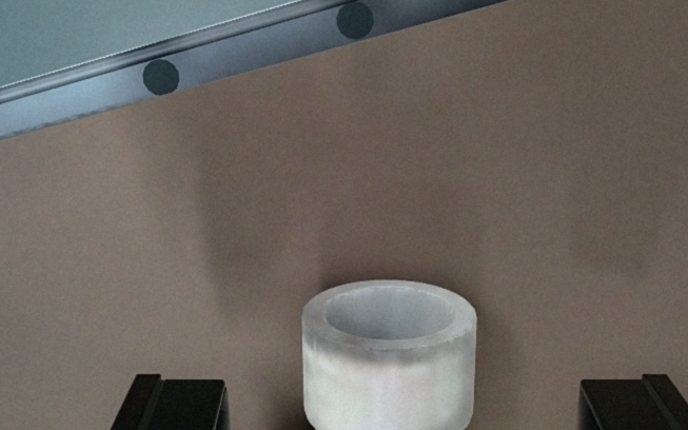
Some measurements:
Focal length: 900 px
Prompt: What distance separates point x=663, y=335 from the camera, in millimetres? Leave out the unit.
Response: 194

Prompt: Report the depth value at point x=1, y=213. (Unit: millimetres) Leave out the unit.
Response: 184

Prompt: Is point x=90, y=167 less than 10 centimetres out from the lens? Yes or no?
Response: no

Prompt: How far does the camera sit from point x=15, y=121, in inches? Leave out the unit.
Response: 7.1

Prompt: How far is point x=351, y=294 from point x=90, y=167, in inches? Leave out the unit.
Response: 2.3

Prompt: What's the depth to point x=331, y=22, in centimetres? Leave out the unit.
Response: 17.6

